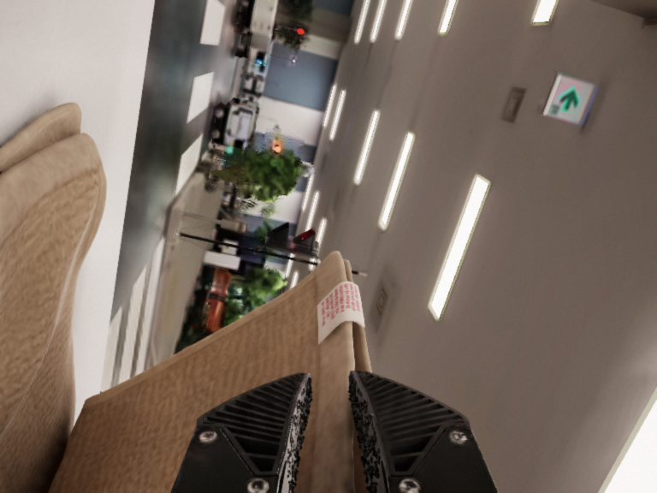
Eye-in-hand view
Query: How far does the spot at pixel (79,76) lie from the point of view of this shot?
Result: 25.9 centimetres
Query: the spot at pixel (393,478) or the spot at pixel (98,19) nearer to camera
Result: The spot at pixel (393,478)
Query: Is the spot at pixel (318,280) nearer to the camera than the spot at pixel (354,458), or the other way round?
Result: The spot at pixel (354,458)
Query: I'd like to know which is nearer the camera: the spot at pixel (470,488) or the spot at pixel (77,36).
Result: The spot at pixel (470,488)
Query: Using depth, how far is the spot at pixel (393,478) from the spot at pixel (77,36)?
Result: 23.8 centimetres
